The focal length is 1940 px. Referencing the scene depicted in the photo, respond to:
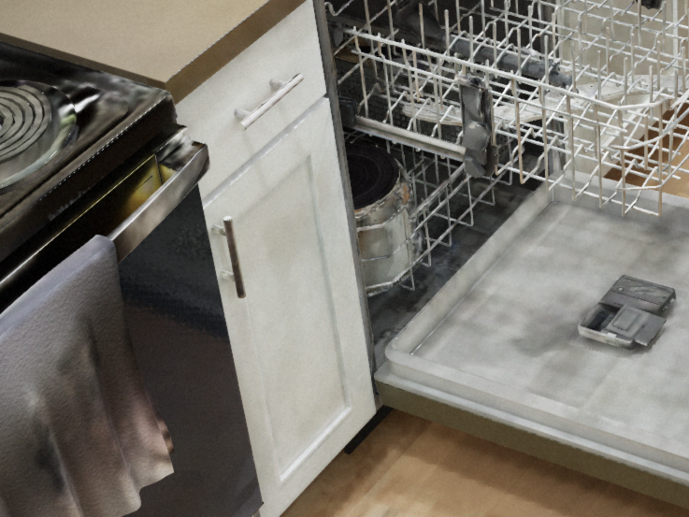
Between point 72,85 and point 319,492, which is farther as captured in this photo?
point 319,492

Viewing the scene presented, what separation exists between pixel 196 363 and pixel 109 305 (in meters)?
0.306

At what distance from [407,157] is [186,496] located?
1.032m

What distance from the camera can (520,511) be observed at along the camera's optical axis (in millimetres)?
2977

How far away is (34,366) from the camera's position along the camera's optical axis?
2135mm

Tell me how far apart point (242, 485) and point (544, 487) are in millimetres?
554

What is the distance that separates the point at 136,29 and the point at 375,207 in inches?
25.43

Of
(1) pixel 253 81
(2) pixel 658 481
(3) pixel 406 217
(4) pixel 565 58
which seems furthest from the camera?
(4) pixel 565 58

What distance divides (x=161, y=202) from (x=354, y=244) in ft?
2.039

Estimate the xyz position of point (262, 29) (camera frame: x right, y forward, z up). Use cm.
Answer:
(-10.5, 247.5, 29.2)

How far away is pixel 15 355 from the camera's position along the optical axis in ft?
6.913

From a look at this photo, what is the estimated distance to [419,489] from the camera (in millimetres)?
3041

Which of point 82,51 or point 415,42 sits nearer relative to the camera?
point 82,51

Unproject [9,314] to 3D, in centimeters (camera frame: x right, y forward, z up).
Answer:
(-36.5, 210.6, -6.1)

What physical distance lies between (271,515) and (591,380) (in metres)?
0.523

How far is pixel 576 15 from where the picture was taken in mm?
3185

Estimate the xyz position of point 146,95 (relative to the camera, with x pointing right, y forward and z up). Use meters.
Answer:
(-0.237, 2.320, 0.195)

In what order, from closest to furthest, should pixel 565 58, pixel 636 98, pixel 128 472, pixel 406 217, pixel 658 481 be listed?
pixel 128 472
pixel 658 481
pixel 406 217
pixel 565 58
pixel 636 98

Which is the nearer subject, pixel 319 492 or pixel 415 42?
pixel 319 492

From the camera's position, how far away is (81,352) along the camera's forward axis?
220.1cm

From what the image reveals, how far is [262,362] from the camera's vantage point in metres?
2.722

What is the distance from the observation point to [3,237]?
7.020 ft

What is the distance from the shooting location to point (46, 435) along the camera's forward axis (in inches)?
85.54
